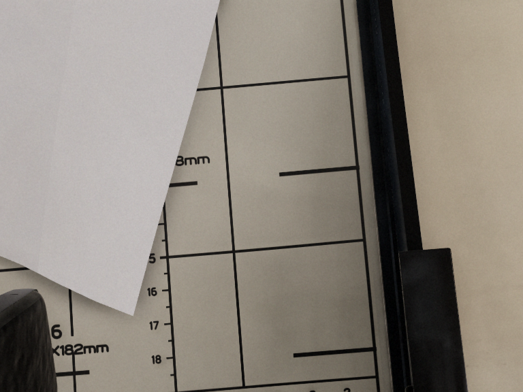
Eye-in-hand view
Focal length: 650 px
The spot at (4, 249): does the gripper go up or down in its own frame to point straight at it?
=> It's down in the gripper's frame.
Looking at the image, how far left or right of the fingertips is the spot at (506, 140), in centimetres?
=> Probably 7.7 centimetres right.
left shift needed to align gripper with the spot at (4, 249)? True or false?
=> true
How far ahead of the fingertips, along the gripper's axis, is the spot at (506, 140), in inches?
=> About 5.2 inches, forward only.
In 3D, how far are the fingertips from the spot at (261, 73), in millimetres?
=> 113 millimetres.
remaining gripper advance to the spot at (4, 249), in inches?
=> 3.4 inches or so.
